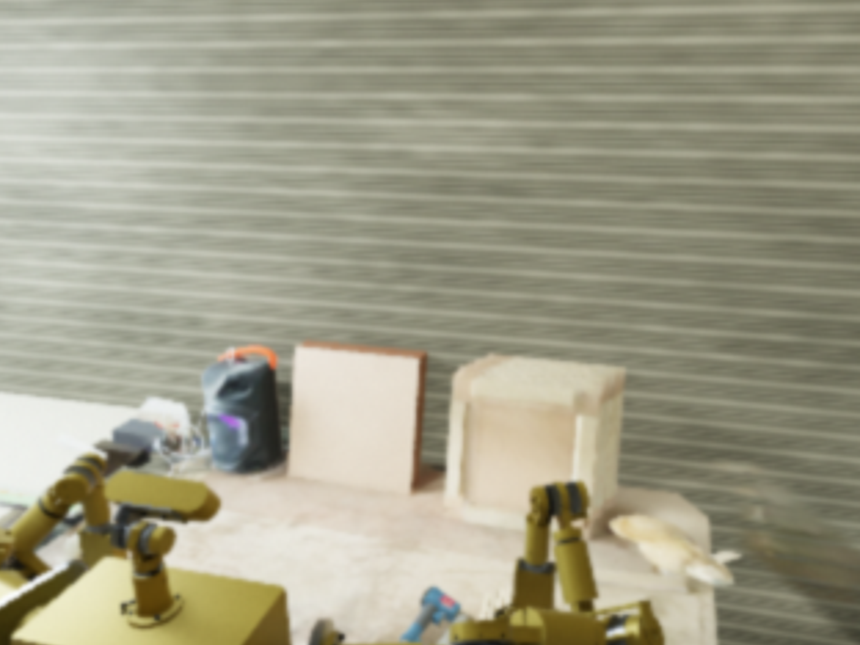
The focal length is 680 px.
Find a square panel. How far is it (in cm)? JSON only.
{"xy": [359, 403], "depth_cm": 227.1}
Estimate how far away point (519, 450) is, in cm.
204.9
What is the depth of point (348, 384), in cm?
227.8
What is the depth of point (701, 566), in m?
1.799
